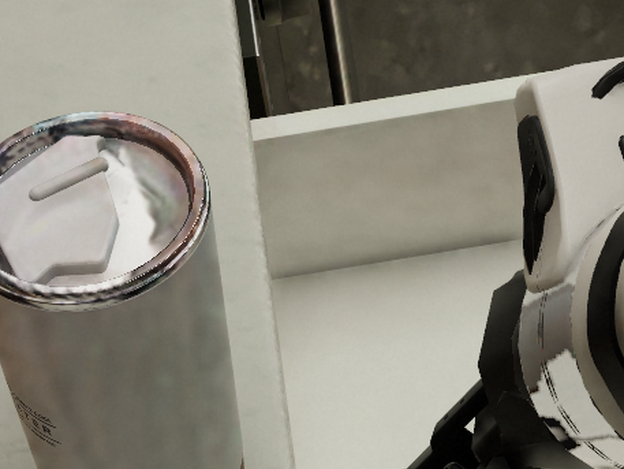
- Who's closer to the camera, the white tumbler near (85,369) or the spot at pixel (354,275)?
- The white tumbler near (85,369)
- Who's closer to the camera, the spot at pixel (471,78) or the spot at pixel (197,414)?
- The spot at pixel (197,414)
- Who's closer to the camera, the spot at pixel (4,157) or the spot at pixel (141,7)?
- The spot at pixel (4,157)
- Less than 3 meters between the lens and the spot at pixel (257,391)?
- Yes
- Camera-to-spot at pixel (120,45) range?
- 1.42 meters
